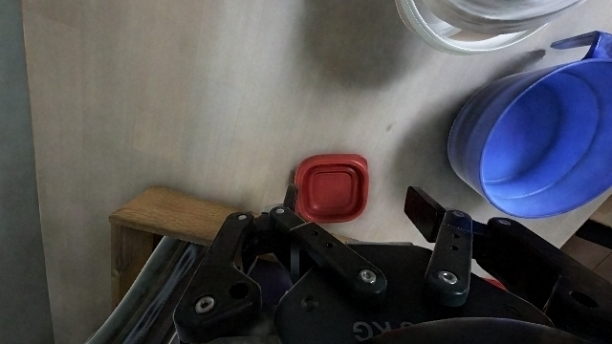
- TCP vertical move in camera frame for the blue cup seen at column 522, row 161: Up
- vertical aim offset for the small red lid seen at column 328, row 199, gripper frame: 2.3 centimeters down
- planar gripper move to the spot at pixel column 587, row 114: 18.0 centimeters to the right, then 5.7 centimeters up
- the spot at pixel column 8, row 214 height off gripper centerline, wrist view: 2.8 centimeters down
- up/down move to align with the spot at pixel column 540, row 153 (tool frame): 2.1 centimeters up
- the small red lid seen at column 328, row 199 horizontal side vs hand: Left
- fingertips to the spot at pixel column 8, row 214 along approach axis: 0.5 centimeters
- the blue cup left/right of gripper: Right
